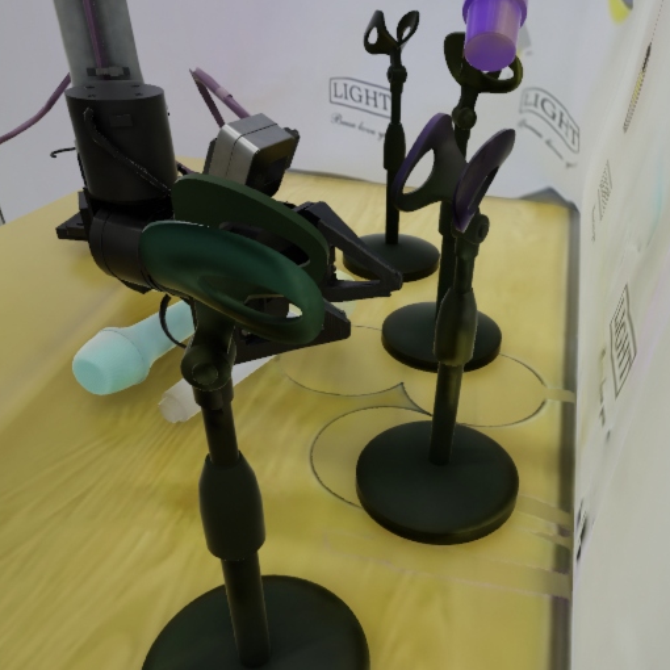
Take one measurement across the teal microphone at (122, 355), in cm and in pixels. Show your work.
True size ≈ 4.9 cm
Edge pixels: (108, 327), (136, 383)
Apparent size = sqrt((136 - 108)^2 + (383 - 327)^2) = 63 px
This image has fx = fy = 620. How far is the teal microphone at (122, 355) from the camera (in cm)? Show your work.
Distance = focal length * true size / apparent size = 620 * 4.9 / 63 = 48.2 cm
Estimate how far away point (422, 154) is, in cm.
30.4
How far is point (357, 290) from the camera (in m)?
0.42
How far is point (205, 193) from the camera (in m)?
0.19
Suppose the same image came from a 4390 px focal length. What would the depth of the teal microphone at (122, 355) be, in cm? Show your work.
Distance = focal length * true size / apparent size = 4390 * 4.9 / 63 = 341.4 cm
